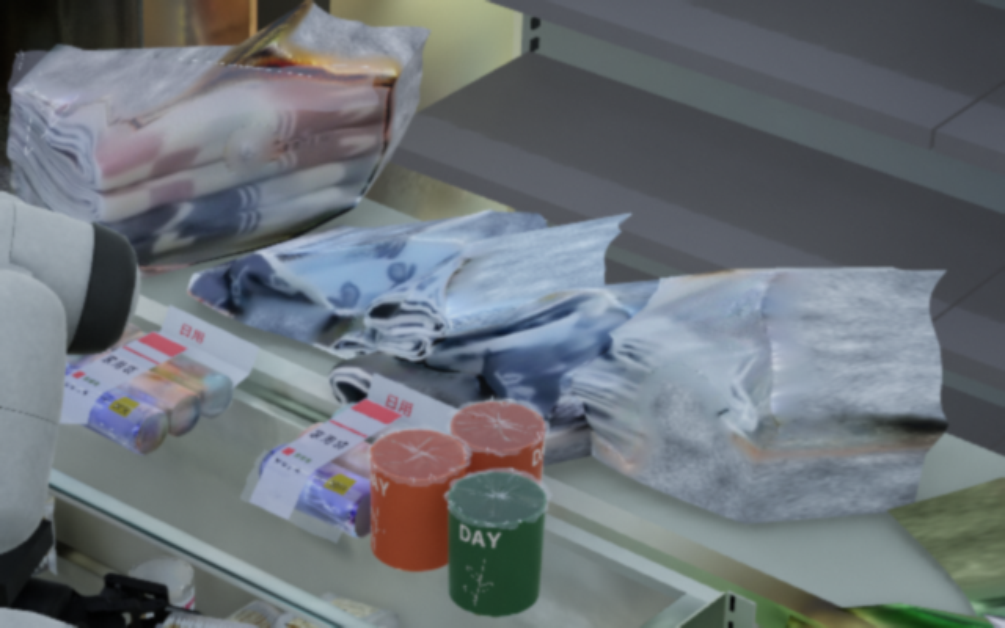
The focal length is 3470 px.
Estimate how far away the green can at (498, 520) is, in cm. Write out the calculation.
True span ≈ 11.8 cm
Opposite edges: (498, 467), (498, 617)
Span in the image = 617 − 467 = 150 px
Depth = focal length × true span / span in the image = 3470 × 11.8 / 150 = 273.0 cm
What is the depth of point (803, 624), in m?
2.733
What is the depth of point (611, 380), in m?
2.896
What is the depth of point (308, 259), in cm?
311.0
